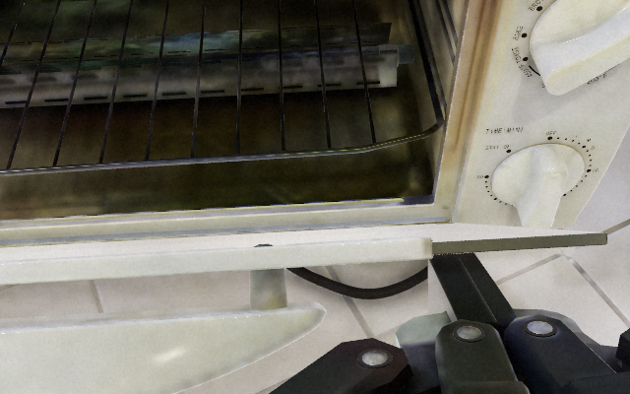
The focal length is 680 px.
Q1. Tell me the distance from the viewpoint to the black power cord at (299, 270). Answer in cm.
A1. 33.9

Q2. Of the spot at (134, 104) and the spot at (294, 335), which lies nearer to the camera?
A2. spot at (294, 335)

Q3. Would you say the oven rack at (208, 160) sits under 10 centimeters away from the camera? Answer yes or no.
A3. no

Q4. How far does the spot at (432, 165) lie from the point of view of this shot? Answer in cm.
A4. 34.3

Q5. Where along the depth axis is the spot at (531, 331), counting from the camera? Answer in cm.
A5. 12.2

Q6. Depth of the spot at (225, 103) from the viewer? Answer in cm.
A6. 38.4

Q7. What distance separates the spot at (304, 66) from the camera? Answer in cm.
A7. 36.5

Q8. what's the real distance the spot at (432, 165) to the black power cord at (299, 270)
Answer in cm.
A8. 8.5

